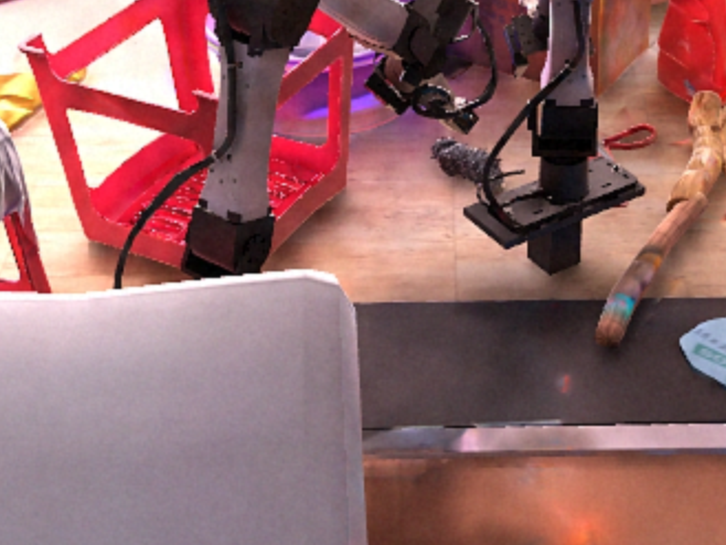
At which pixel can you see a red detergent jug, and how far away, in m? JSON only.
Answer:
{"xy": [698, 20], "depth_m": 2.219}

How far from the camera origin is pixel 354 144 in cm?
224.7

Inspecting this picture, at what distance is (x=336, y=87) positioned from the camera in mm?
2072

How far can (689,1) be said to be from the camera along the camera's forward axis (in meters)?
2.21

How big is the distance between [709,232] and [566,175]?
0.909 feet

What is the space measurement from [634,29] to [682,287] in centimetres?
62.1

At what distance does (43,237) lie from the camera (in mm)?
2083

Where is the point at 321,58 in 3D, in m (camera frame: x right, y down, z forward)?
(-0.054, -0.277, 1.939)

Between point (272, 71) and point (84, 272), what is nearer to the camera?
point (272, 71)

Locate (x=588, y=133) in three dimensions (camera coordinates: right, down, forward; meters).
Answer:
(0.280, -0.173, 1.848)

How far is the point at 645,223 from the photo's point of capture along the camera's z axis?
80.36 inches

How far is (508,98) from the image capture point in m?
2.34

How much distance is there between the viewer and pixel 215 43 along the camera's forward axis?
87.30 inches

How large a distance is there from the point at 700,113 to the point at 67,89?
915 millimetres

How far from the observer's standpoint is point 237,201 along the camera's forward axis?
1622 millimetres

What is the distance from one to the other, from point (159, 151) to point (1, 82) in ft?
1.14

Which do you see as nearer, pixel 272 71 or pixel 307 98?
pixel 272 71

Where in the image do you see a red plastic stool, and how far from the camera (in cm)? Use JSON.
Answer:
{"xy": [148, 166], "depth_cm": 215.8}
